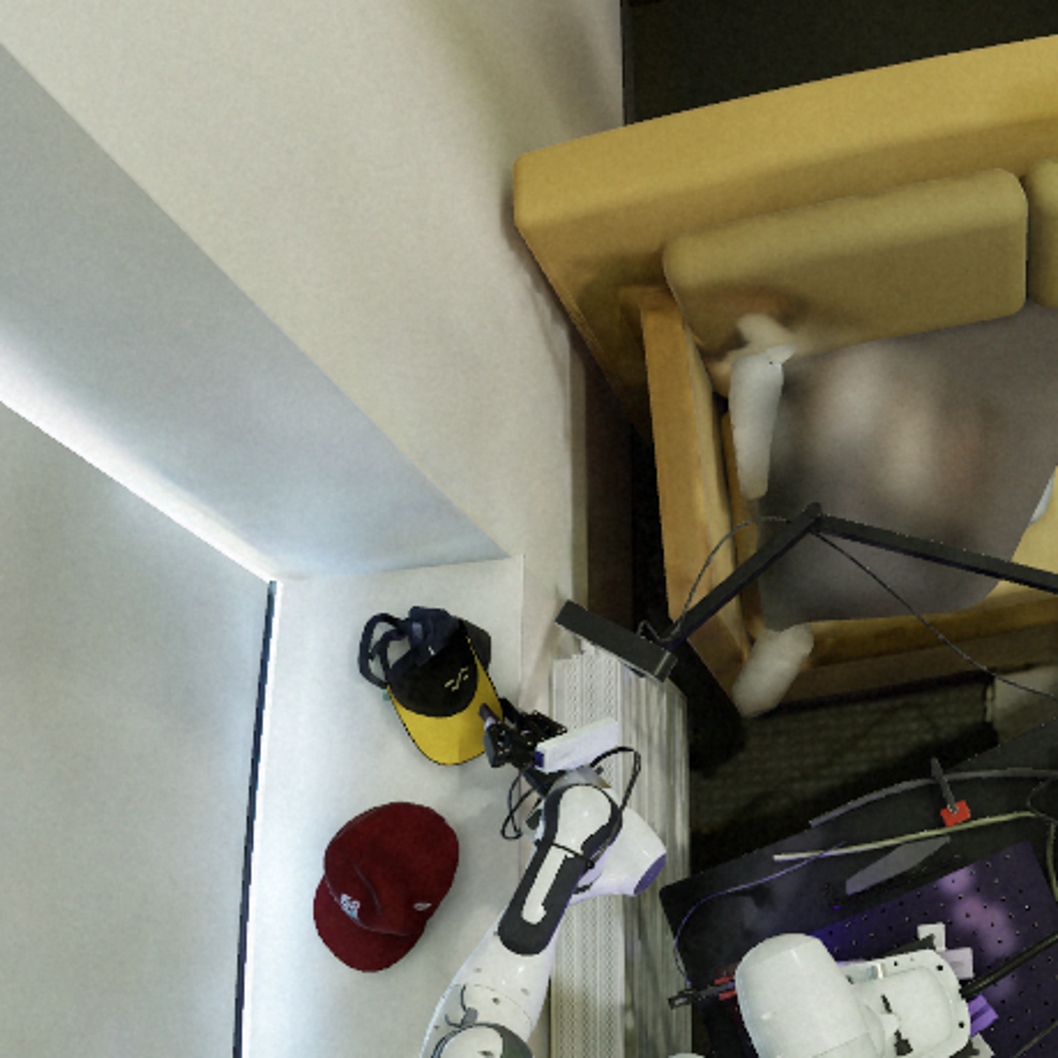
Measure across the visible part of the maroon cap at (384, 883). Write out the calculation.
Real size ≈ 18.1 cm
Edges: (325, 848), (433, 913)
Size in pixels = √((433 - 325)² + (913 - 848)²) = 126 px
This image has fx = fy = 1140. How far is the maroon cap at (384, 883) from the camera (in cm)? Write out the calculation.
Depth = focal length · real size / size in pixels = 1140 · 18.1 / 126 = 163.8 cm
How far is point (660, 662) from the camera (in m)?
1.240
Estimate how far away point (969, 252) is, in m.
1.762
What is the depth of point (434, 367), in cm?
157.5
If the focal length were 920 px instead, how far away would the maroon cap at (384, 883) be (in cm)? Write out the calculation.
Depth = focal length · real size / size in pixels = 920 · 18.1 / 126 = 132.2 cm
